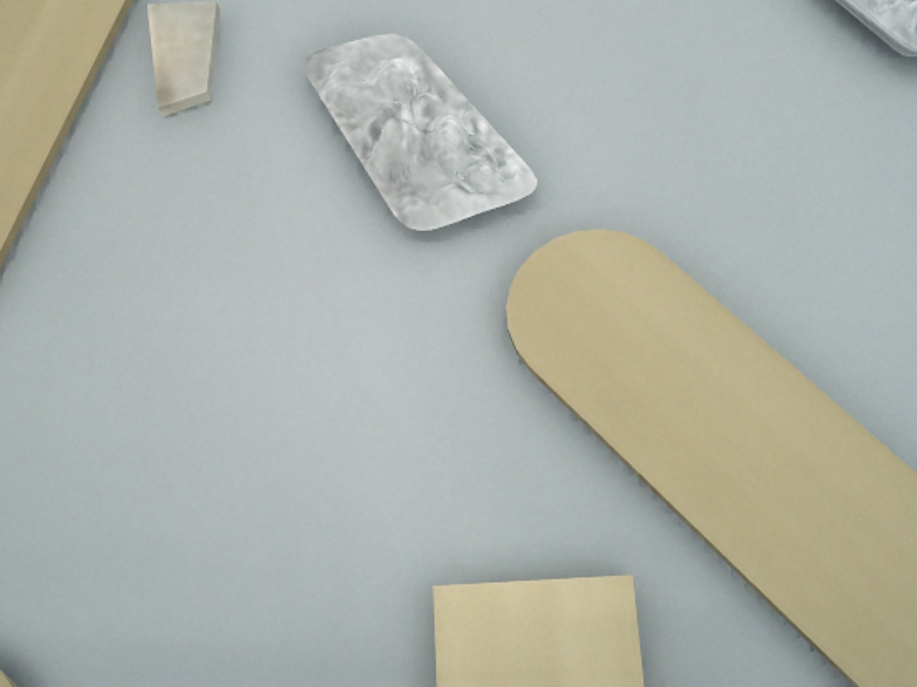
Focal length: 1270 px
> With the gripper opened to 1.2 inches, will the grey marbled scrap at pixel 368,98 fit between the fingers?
Yes
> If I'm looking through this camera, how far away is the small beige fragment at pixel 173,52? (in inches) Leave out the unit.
6
